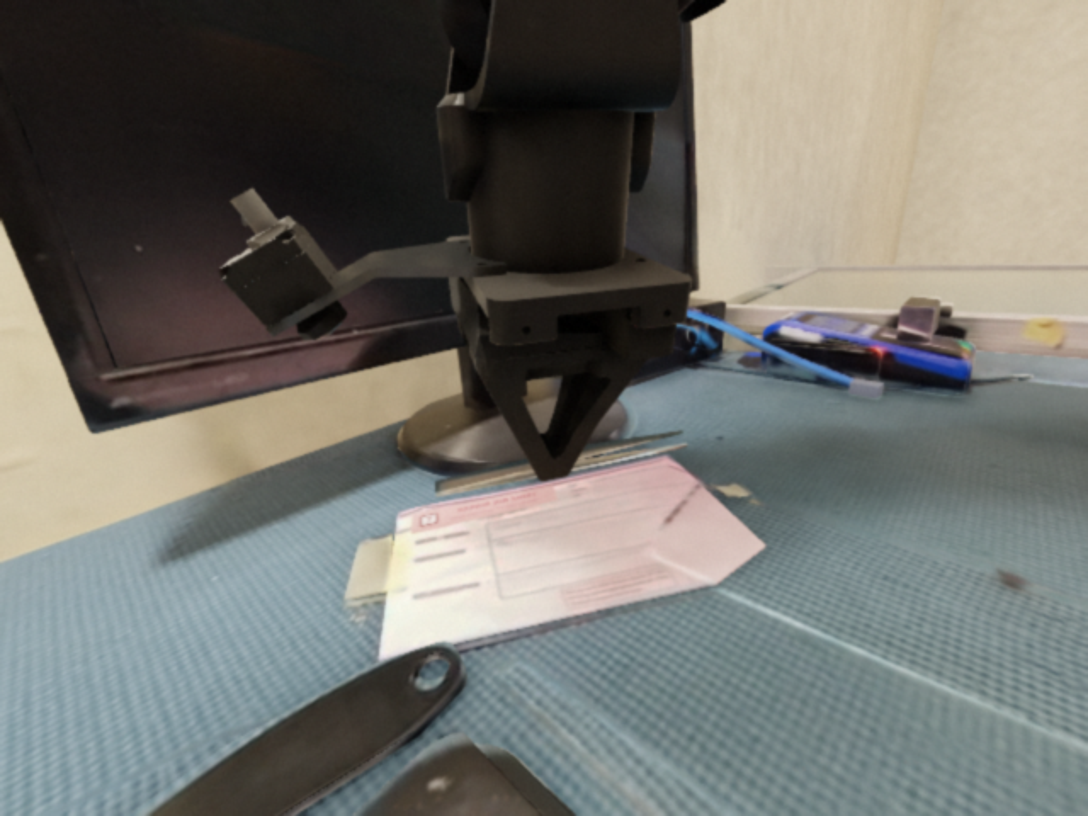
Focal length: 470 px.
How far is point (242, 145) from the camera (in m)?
0.21
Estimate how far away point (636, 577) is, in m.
0.19
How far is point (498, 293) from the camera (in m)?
0.13
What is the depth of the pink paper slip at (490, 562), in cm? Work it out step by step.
True span ≈ 17.7 cm
Edges: (345, 596), (727, 509)
Span in pixels = √((727 − 345)² + (596 − 509)²) = 392 px
Depth = focal length × true span ÷ span in pixels = 470 × 17.7 ÷ 392 = 21.2 cm
